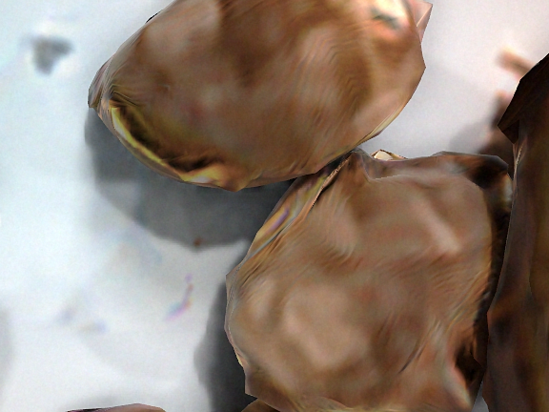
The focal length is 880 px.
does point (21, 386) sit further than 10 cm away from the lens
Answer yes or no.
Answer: Yes.
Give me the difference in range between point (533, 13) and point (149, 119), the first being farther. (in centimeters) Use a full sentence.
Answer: Along the depth axis, point (533, 13) lies beyond point (149, 119) by 2.7 cm.
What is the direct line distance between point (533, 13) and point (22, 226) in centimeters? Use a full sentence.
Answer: In the real scene, point (533, 13) and point (22, 226) are separated by 10.7 cm, point to point.
